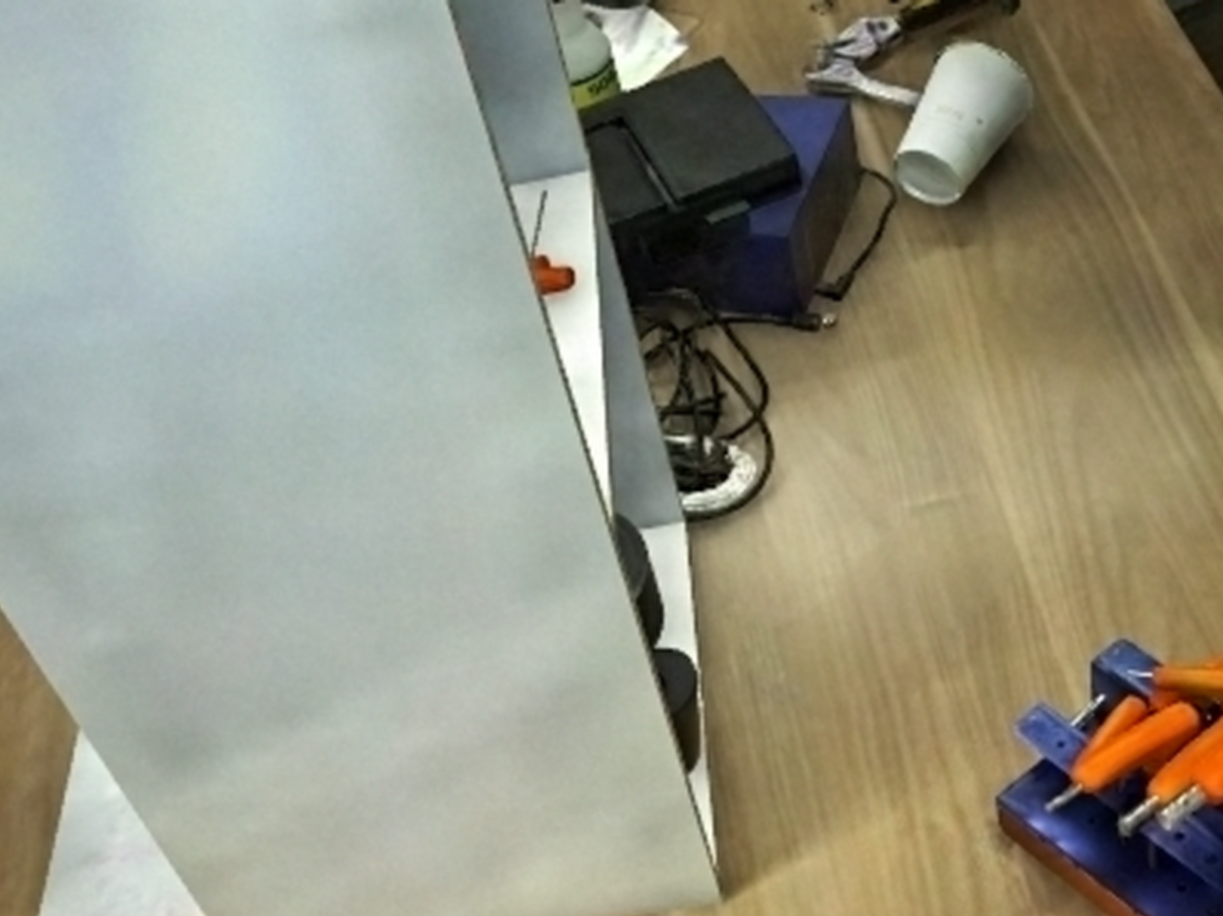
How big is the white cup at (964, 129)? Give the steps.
Physical size ~ 12.8 cm
Endpoints: (933, 202), (998, 49)
Size in pixels = sqrt((998 - 933)**2 + (202 - 49)**2) = 166 px
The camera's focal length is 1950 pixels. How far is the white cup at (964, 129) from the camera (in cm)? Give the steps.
Depth = focal length * physical size / size in pixels = 1950 * 12.8 / 166 = 150.4 cm
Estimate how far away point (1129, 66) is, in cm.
163.0
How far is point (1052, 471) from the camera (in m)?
1.334
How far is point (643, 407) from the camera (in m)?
1.266
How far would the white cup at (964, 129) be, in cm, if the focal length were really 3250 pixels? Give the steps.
Depth = focal length * physical size / size in pixels = 3250 * 12.8 / 166 = 250.6 cm
